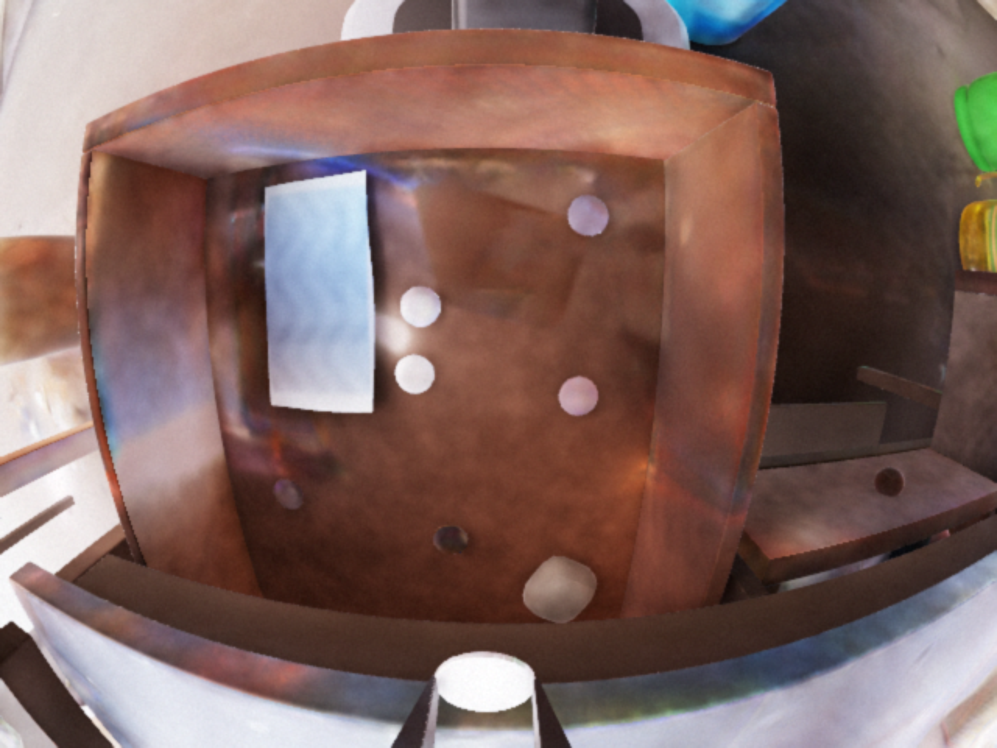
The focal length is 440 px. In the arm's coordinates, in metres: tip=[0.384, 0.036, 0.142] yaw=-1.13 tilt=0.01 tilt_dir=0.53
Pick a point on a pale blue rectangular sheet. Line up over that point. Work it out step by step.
Pale blue rectangular sheet: at (321, 268)
Where the gripper would land: (493, 429)
Gap right in the picture ≈ -0.104 m
Gap up in the picture ≈ 0.103 m
Picture right, in the arm's axes = (cos(yaw), sin(yaw)) = (cos(-1.13), sin(-1.13)) = (0.427, -0.904)
Picture up, in the arm's axes = (-sin(yaw), cos(yaw)) = (0.904, 0.427)
Move = gap right × picture right + gap up × picture up = -0.104 × (0.427, -0.904) + 0.103 × (0.904, 0.427) = (0.049, 0.138) m
Target = tip + move = (0.384, 0.036) + (0.049, 0.138) = (0.433, 0.174) m
Distance to move = √(0.049² + 0.138²) = 0.146 m
Lined up to begin with (within 0.02 m)? 0.146 ≥ 0.02, so no
